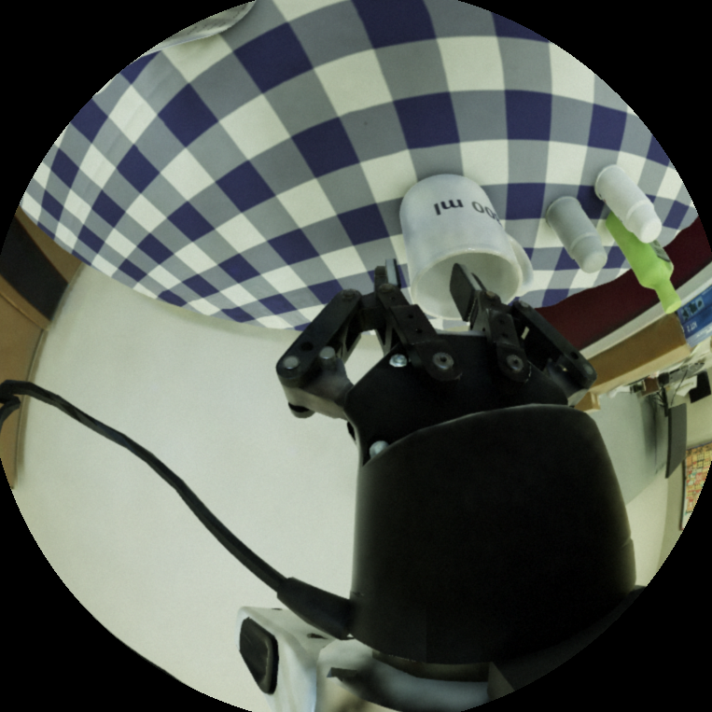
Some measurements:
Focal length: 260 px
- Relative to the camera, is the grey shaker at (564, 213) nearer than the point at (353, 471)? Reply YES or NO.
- YES
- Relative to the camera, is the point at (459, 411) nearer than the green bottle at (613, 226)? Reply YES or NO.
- YES
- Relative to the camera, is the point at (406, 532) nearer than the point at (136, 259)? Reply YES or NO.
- YES
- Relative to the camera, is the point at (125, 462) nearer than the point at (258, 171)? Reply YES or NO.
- NO
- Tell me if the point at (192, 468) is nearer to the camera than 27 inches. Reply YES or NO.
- YES
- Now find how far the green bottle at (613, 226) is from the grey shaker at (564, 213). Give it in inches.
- 3.1 inches
